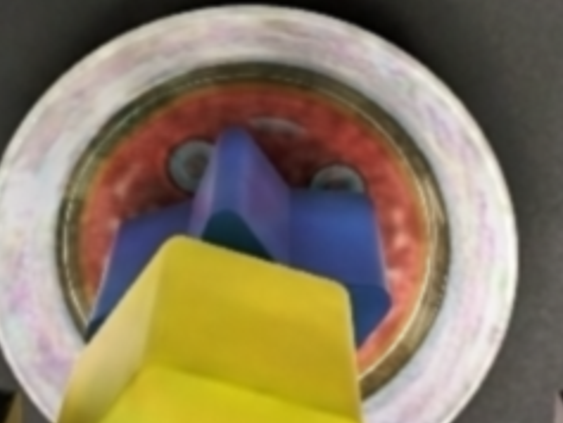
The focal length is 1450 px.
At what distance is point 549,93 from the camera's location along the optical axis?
0.790ft

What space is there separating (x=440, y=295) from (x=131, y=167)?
56 millimetres

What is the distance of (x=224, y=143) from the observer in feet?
0.749

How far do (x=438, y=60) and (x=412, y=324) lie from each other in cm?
4.5

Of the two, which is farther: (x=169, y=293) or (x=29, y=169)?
(x=29, y=169)

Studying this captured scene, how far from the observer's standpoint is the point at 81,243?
0.243m

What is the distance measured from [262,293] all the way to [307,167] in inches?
2.15

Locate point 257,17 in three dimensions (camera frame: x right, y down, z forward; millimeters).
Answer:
(-4, -29, 219)

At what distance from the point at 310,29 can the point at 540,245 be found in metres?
0.060

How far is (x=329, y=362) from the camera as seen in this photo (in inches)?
6.91

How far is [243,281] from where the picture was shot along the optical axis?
0.190m

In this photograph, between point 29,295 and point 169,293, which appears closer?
point 169,293

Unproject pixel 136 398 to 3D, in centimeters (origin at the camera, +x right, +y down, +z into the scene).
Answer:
(-1.6, 2.1, 16.3)

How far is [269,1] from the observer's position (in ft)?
0.770

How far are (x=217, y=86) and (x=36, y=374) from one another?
0.185 ft

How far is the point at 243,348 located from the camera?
0.172 m

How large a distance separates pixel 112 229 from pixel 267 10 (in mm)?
48

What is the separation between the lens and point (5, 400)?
16.7 centimetres

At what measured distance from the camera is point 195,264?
0.623 ft

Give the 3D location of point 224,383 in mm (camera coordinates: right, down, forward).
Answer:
(-6, 19, 162)
